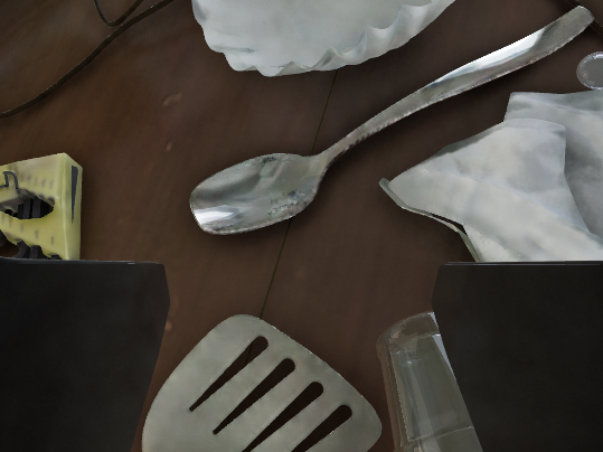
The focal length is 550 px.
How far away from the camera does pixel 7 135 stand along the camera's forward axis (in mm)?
326

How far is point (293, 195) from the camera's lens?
263 millimetres

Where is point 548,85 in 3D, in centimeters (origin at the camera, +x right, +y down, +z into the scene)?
(11.5, -6.5, 25.9)

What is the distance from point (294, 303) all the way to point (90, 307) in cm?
17.4

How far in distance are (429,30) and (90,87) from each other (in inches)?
7.85

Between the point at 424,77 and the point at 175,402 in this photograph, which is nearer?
the point at 175,402

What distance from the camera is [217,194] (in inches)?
10.27

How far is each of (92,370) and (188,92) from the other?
254mm

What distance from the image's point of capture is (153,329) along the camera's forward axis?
0.347ft

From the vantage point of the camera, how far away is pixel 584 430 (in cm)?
6.6

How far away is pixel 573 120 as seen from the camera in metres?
0.23

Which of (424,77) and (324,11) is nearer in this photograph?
(424,77)

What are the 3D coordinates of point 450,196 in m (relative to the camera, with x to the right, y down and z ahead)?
(0.058, -0.012, 0.216)

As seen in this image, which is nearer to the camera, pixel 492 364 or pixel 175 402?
pixel 492 364

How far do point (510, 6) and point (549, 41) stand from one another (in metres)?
0.03

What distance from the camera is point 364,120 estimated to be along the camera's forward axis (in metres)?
0.27

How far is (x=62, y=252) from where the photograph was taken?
26.7 centimetres

